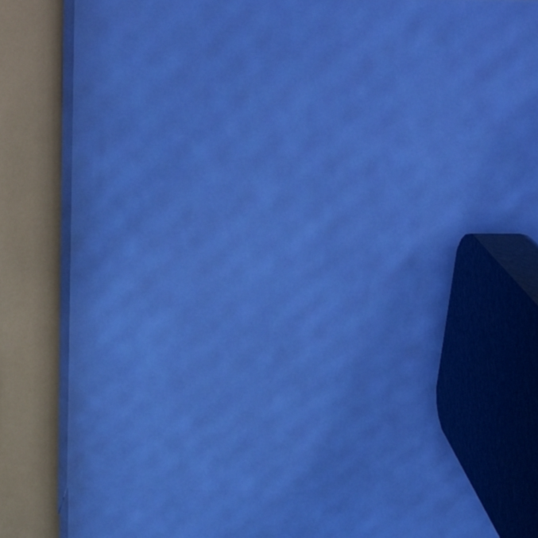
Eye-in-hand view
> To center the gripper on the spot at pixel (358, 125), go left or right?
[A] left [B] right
[B] right
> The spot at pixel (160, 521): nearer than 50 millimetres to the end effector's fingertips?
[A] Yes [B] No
[A] Yes
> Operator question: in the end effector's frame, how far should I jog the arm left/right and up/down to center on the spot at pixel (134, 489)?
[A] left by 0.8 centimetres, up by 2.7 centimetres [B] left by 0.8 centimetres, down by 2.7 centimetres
[B] left by 0.8 centimetres, down by 2.7 centimetres
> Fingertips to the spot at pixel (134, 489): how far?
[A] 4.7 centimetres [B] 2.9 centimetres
[B] 2.9 centimetres
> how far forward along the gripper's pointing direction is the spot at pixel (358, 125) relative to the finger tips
0.7 centimetres
